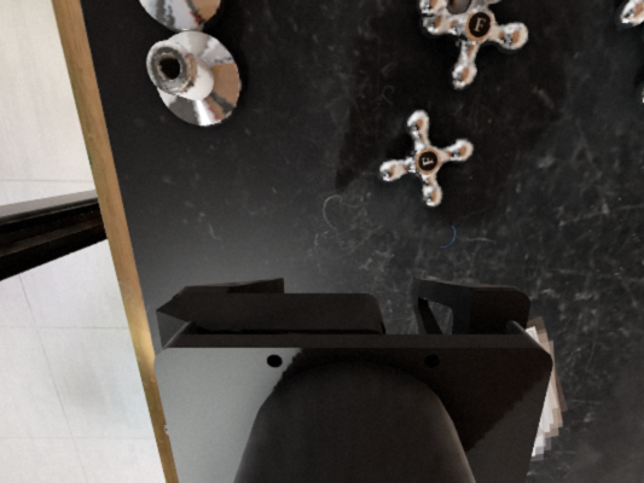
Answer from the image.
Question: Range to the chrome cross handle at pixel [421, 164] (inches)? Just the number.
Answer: 7.7

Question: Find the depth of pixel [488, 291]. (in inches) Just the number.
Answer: 3.9

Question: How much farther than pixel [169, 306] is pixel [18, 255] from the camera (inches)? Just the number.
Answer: 18.2

